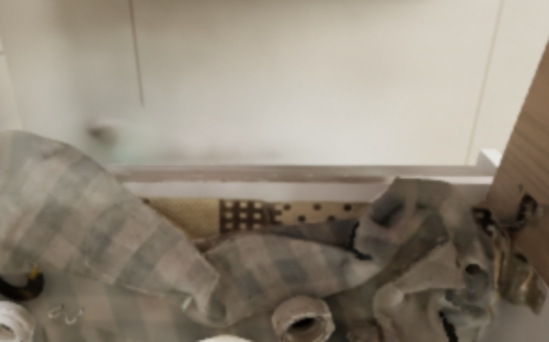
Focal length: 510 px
1. From this vantage point, how far off is the patterned mat at (192,214), in centimeters? No need to be exact. Digits only.
40
2. How far away does the spot at pixel (298,41) sit from the point where this was shot, in centimeters? No need to be exact. Digits only.
65
3. Quick one: depth of the black washer at (38,277), in centimeters? No need to be exact. Digits only.
40
4. Next: the spot at pixel (82,15) or the coupling nut at (307,309), which is closer to the camera?
coupling nut at (307,309)
5. the depth at the crumpled rag at (395,339), in centimeters? No need to be exact. Digits only.
43
6. Out of the spot at pixel (278,121) and the spot at pixel (19,263), which is closer in?
spot at pixel (19,263)
7. Can you see whether the spot at pixel (458,296) or the spot at pixel (105,116) is farther from the camera?
spot at pixel (105,116)
